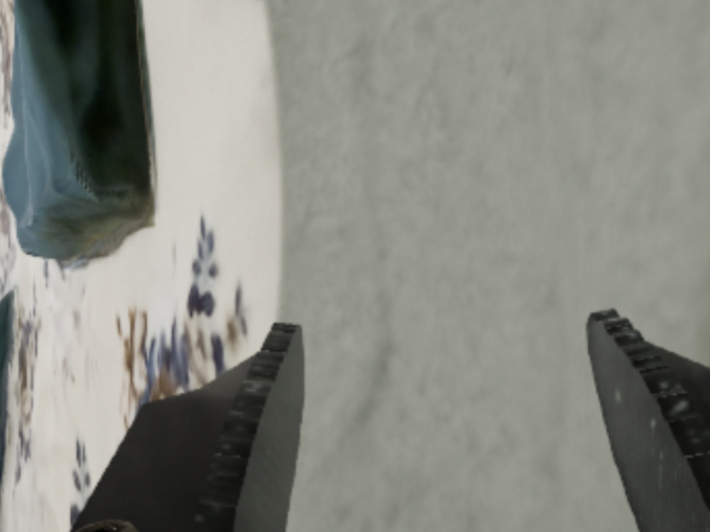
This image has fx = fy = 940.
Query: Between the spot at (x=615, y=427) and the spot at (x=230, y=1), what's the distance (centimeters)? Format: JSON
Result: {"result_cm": 32.2}
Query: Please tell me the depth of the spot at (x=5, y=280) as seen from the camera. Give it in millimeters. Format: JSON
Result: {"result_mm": 1338}
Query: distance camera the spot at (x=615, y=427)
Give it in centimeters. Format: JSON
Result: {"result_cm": 11.2}
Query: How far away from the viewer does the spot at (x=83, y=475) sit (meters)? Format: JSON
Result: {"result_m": 0.692}
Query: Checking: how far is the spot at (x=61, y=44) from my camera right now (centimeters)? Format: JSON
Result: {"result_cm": 50.6}
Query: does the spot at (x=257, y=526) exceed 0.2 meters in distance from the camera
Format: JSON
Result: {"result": false}
